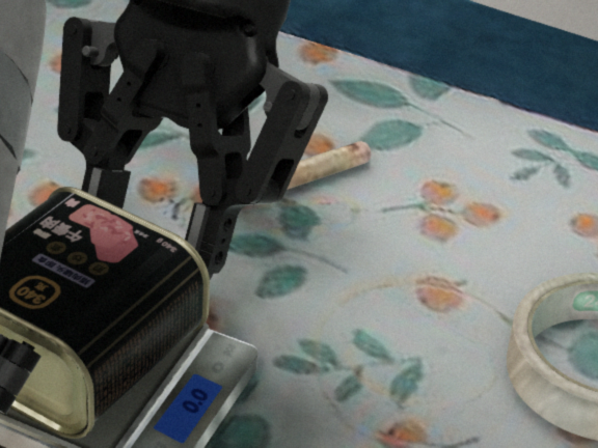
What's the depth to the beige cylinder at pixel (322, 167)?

33.1 in

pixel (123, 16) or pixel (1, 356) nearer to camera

Pixel (1, 356)

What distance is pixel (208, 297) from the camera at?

27.3 in

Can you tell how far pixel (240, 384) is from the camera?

27.9 in

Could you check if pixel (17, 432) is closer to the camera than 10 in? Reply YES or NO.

NO

